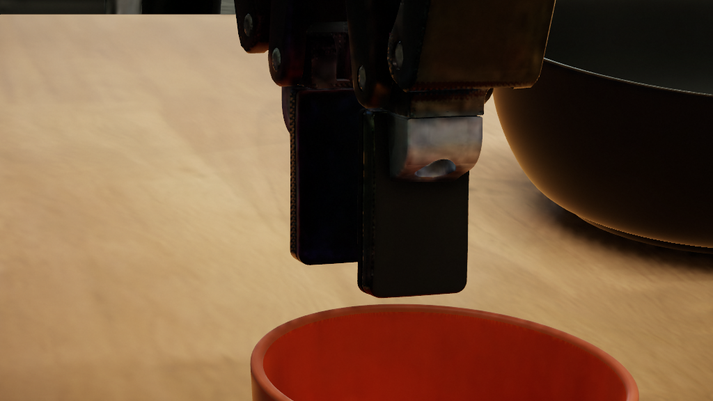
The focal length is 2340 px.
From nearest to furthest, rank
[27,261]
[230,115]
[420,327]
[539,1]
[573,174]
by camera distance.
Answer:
1. [539,1]
2. [420,327]
3. [27,261]
4. [573,174]
5. [230,115]

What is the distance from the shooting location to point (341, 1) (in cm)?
49.7

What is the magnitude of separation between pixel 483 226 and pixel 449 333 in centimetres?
33.9

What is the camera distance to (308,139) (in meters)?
0.500

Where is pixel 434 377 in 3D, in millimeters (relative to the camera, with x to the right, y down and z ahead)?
(17, 38, 503)

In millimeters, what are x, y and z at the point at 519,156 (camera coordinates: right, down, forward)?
(59, -16, 846)

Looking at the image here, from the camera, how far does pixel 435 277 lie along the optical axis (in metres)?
0.471

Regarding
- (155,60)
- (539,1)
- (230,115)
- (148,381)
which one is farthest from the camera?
(155,60)

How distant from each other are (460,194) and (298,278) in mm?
302

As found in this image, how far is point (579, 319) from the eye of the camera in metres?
0.753

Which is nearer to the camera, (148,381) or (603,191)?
(148,381)

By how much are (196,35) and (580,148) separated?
0.322 m

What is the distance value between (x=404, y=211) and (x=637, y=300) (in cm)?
32.2

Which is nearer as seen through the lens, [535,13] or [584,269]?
[535,13]

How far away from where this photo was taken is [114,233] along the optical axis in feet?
2.616

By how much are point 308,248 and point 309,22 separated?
4.9 centimetres

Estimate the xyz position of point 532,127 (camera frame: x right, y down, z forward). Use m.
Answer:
(0.062, -0.026, 0.821)

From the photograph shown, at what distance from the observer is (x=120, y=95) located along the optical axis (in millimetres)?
970

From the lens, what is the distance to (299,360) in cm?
48.7

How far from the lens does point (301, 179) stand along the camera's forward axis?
0.501 m

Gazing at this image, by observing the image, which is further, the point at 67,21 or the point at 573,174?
the point at 67,21

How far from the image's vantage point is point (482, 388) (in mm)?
502

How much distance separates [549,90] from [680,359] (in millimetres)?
123
